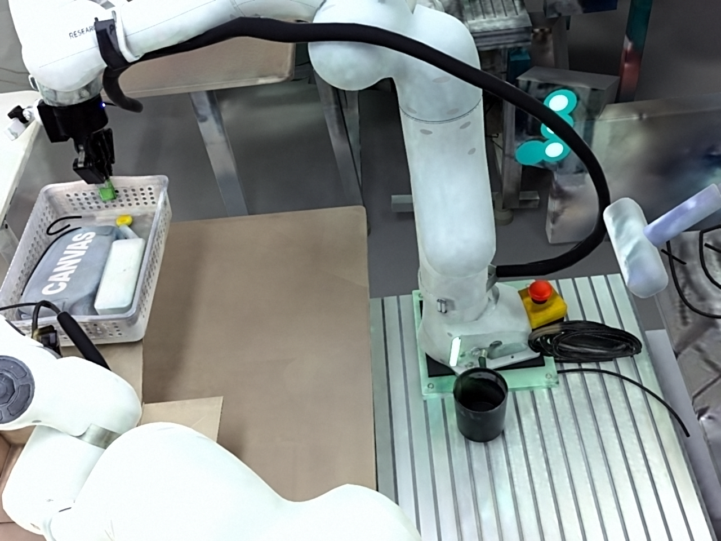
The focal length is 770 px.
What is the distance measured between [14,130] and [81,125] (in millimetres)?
109

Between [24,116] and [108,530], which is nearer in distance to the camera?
[108,530]

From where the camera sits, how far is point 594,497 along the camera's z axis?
1197mm

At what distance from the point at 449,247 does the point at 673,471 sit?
20.67 inches

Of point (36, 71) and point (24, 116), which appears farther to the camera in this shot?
point (24, 116)

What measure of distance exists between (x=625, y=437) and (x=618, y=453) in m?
0.032

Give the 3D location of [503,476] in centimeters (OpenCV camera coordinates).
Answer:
(22.8, 32.9, 123.1)

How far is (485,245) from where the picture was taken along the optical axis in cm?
106.5

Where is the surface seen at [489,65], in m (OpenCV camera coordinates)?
(0.404, -0.642, 2.410)

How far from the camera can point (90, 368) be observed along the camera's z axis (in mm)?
833

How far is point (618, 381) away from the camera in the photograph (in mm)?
1321

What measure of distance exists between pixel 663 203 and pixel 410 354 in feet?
4.467

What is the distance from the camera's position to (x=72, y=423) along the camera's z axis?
2.617 feet

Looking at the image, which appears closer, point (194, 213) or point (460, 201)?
point (460, 201)

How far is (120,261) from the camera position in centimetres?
113.3

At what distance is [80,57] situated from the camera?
3.197 feet

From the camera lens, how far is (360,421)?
1158 millimetres
